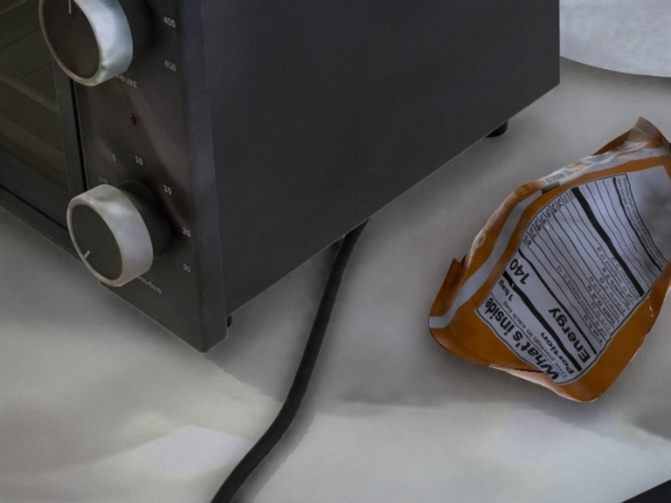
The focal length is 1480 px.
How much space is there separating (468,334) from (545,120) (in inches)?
6.74

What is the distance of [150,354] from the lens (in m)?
0.623

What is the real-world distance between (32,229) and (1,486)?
0.160 m

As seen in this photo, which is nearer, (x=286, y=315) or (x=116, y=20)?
(x=116, y=20)

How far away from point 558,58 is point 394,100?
0.112 meters

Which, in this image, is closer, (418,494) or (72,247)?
(418,494)

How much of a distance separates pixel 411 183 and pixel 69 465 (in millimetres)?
192

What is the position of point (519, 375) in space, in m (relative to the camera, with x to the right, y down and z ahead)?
(0.069, 0.046, 0.558)

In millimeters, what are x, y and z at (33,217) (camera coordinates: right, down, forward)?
(-134, -15, 658)

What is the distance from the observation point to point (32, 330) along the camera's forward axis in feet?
2.108

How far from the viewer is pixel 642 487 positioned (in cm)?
54.2

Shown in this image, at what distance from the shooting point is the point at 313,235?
615 millimetres

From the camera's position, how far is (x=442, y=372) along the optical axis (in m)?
0.598

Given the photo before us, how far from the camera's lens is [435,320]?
60.8cm

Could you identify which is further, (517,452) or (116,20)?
(517,452)

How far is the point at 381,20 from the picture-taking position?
589mm

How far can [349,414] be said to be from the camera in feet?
1.920
